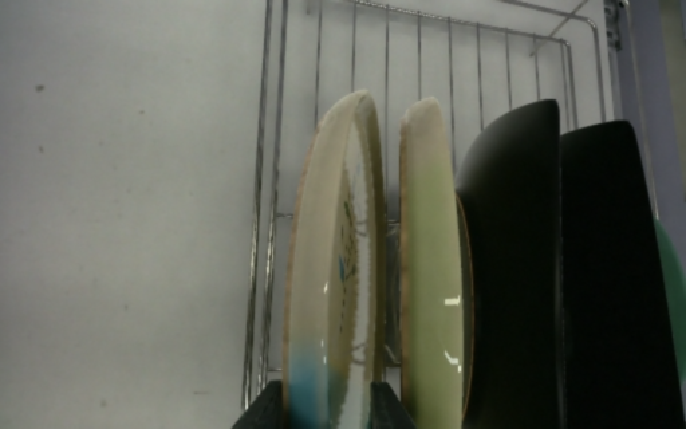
Question: For alignment with the beige green plate at <438, 247>, what lateral step should the arm take?
[A] right: 32 mm
[B] left: 32 mm
Answer: [A]

Question: Left or right of the claw is the spot at <365, 62>?
[A] right
[B] left
Answer: [A]

Question: Which way to the spot at <496, 125> from the tool tip, left or right?
[A] right
[B] left
Answer: [A]

Question: How far must I translate sideways so my jaws align with the spot at <481, 15>?
[A] right: 148 mm
[B] left: 148 mm
Answer: [A]

Question: remaining end effector advance to the spot at <496, 125>?
[A] 109 mm
[B] 67 mm
[C] 177 mm
Answer: [A]

